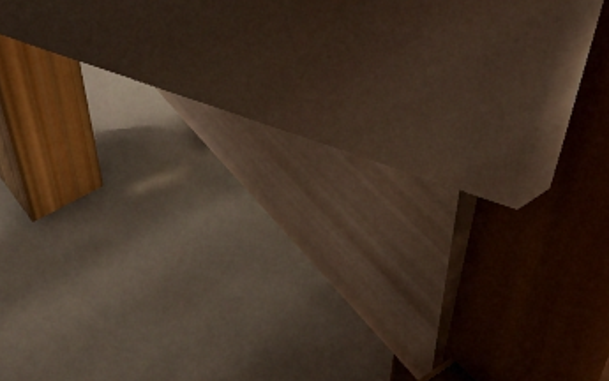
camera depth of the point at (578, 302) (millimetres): 168
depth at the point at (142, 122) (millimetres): 573
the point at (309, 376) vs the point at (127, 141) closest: point at (309, 376)
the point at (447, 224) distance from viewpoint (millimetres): 180
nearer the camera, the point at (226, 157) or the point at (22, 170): point at (226, 157)
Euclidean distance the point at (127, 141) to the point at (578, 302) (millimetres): 422
